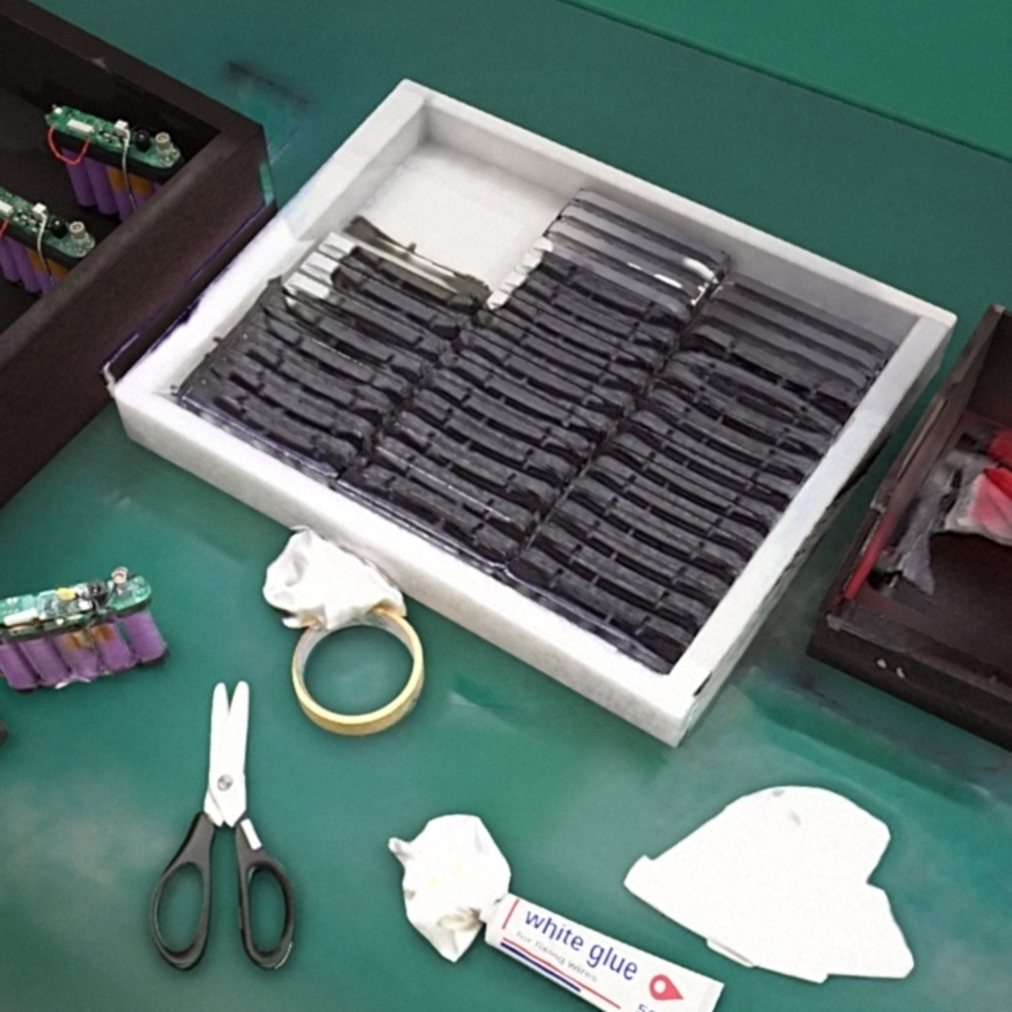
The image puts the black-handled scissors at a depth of 39.7 inches.
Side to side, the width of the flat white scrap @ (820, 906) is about 5.5 inches.
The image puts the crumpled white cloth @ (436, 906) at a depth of 37.8 inches.
